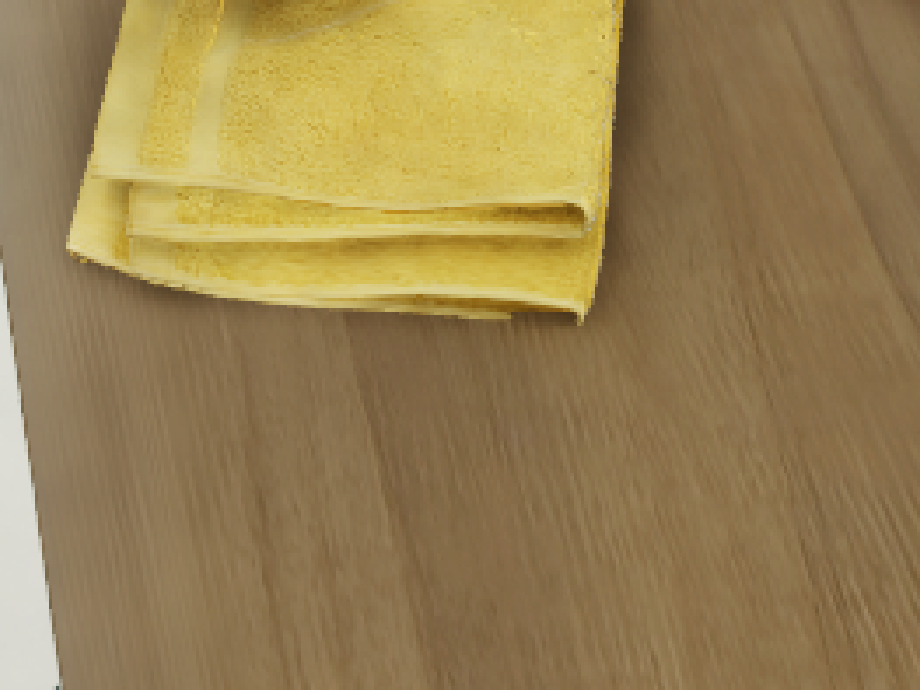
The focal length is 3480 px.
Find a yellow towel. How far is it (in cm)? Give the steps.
Pixel: (418, 183)
Opposite edges: (108, 80), (611, 123)
Size in pixels = √((611 - 108)² + (123 - 80)²) = 505 px
Physical size ≈ 17.0 cm
Distance = focal length · physical size / size in pixels = 3480 · 17.0 / 505 = 117.1 cm
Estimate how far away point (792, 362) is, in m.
1.11
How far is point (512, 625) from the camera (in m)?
1.04
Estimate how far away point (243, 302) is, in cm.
113.4
